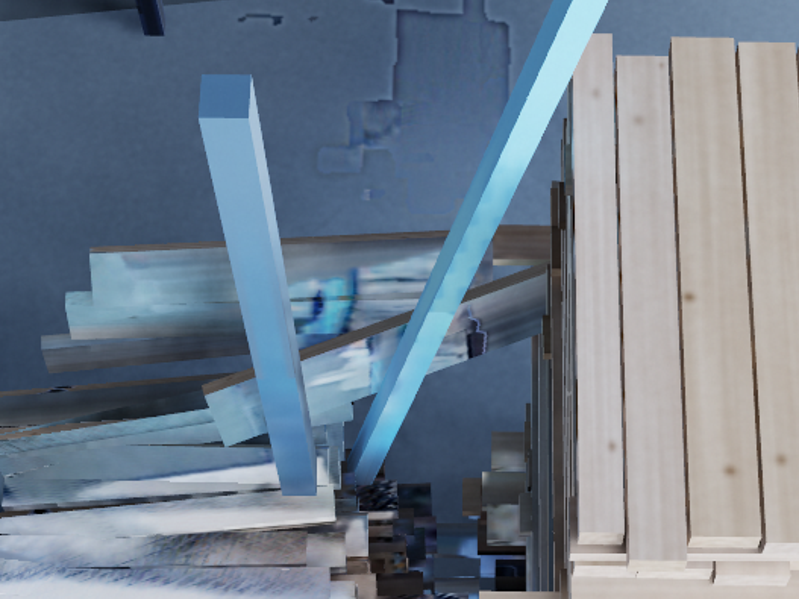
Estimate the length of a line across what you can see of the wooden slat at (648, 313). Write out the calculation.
True size ≈ 5.4 cm
Opposite edges: (620, 314), (677, 313)
Size in pixels = √((677 - 620)² + (314 - 313)²) = 57 px
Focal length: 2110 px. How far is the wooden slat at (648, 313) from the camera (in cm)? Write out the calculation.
Depth = focal length × true size / size in pixels = 2110 × 5.4 / 57 = 199.9 cm
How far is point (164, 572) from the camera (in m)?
2.602
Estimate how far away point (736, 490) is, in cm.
189.5
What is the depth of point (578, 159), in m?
2.042
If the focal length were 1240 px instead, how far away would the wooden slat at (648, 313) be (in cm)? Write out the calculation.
Depth = focal length × true size / size in pixels = 1240 × 5.4 / 57 = 117.5 cm
